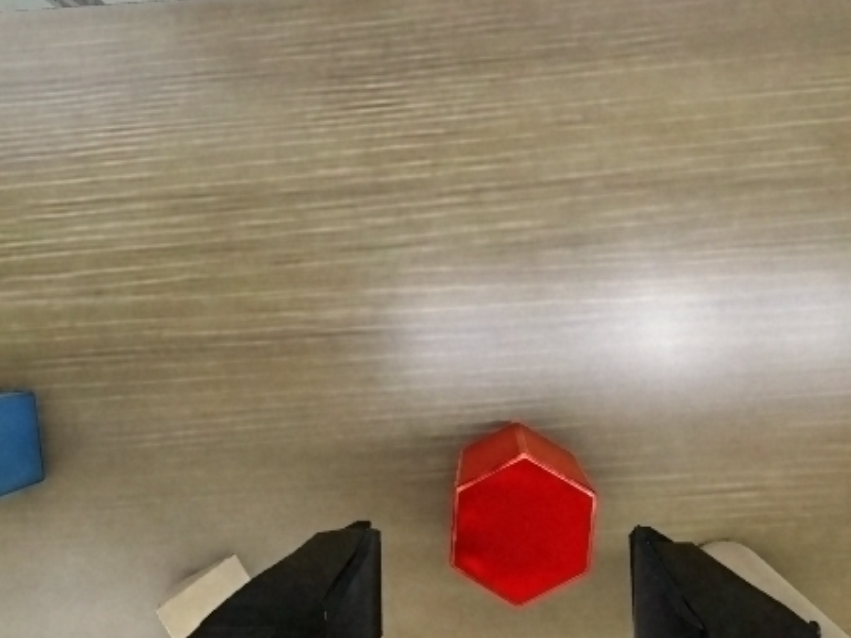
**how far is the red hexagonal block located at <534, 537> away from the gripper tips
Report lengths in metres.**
0.029

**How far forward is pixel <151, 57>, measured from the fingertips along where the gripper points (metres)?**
0.065

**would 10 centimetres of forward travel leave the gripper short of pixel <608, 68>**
No

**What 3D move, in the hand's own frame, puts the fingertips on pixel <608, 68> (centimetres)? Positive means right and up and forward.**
[+3.4, +13.5, +6.6]

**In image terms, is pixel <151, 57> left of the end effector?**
Yes

